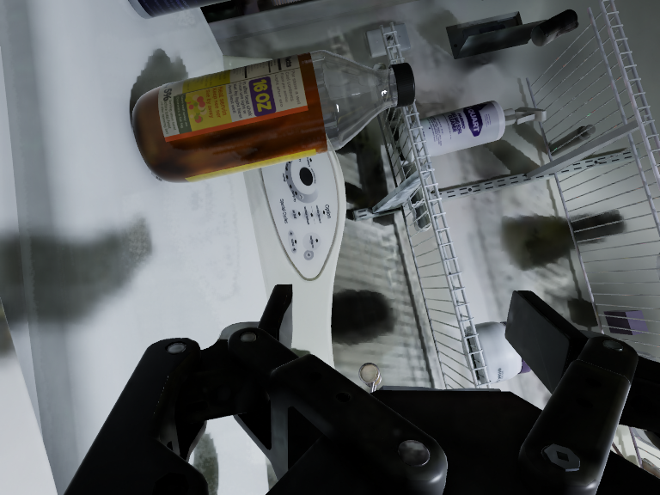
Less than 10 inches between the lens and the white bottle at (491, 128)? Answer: no
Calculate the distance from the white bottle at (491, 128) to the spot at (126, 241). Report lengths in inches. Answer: 29.8 inches
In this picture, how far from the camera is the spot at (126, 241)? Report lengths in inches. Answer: 8.4 inches
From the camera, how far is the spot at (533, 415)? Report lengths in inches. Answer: 3.3 inches
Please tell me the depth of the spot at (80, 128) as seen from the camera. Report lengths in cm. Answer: 19.7 centimetres
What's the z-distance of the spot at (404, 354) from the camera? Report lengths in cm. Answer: 94.1 centimetres
